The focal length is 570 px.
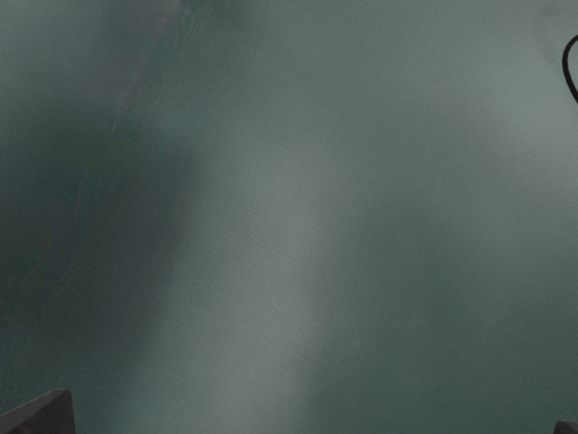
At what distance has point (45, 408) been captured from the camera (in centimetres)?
9.4

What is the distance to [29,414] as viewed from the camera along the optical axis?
0.295ft

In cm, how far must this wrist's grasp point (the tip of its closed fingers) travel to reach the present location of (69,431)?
4.5

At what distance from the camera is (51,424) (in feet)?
0.316

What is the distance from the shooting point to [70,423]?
10.6 centimetres

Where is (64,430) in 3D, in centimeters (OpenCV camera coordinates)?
(-4.1, 3.9, 10.3)

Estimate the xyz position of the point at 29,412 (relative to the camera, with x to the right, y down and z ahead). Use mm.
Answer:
(-41, 31, 91)

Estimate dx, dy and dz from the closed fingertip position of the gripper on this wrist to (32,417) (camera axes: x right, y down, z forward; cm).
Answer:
(-4.4, -0.9, -1.8)

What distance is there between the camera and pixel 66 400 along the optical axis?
0.337ft

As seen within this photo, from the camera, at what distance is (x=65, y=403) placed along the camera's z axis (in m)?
0.102

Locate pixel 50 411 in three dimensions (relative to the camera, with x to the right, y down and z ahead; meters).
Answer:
(-0.040, 0.033, 0.096)

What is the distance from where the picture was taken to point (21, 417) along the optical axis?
0.089m

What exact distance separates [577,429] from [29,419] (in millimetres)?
91

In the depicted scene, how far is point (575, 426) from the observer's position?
0.100 meters

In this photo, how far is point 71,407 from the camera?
106 mm
